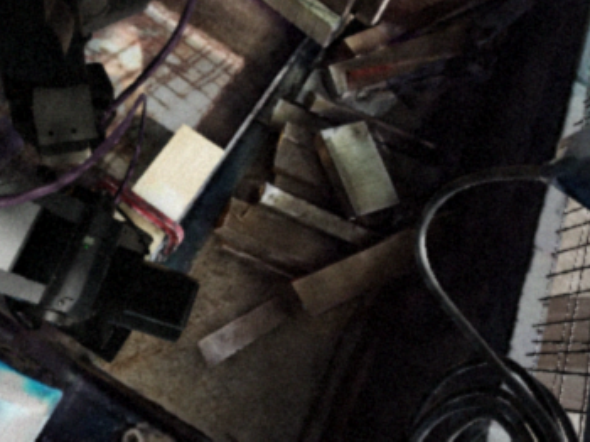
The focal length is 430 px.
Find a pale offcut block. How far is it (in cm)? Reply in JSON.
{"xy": [359, 161], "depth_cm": 60.9}
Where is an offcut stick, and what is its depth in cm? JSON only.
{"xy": [324, 220], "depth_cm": 57.5}
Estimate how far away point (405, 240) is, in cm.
55.8
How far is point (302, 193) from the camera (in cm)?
63.1
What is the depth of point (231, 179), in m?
0.64
